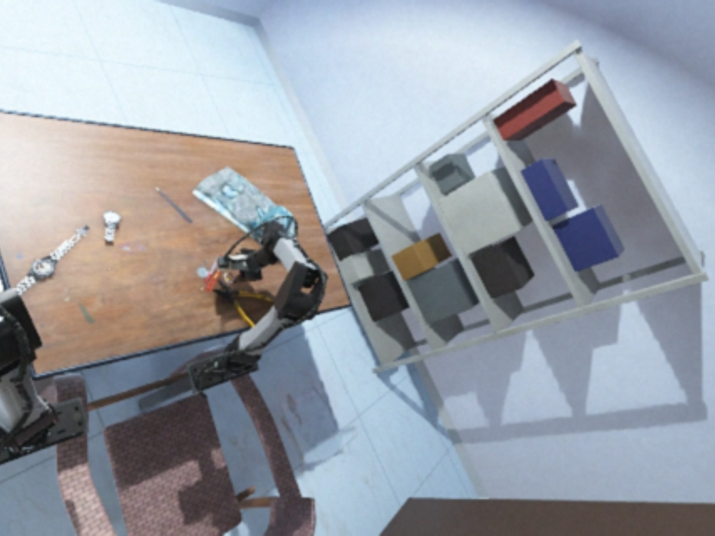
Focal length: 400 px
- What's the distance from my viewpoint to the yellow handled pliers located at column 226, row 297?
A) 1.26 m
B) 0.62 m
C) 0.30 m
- A) 1.26 m
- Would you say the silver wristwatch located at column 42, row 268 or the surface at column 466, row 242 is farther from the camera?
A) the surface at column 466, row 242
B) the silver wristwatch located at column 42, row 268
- A) the surface at column 466, row 242
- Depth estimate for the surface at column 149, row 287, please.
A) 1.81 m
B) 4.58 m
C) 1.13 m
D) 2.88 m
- C) 1.13 m
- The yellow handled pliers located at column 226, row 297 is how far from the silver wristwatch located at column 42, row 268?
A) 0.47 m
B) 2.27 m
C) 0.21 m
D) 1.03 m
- A) 0.47 m
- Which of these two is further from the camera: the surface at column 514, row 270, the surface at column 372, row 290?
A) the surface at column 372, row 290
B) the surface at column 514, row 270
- A) the surface at column 372, row 290
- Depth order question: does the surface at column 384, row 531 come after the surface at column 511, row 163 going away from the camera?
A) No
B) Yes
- B) Yes
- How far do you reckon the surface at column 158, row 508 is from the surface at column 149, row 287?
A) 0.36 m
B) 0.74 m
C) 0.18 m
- B) 0.74 m
